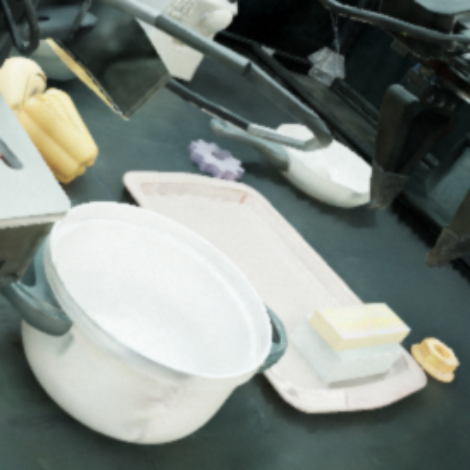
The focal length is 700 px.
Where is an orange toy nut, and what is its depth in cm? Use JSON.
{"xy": [427, 358], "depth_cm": 50.0}
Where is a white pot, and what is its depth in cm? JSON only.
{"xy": [142, 317], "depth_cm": 39.1}
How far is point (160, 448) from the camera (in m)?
0.32
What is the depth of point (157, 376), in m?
0.28
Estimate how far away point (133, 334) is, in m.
0.38
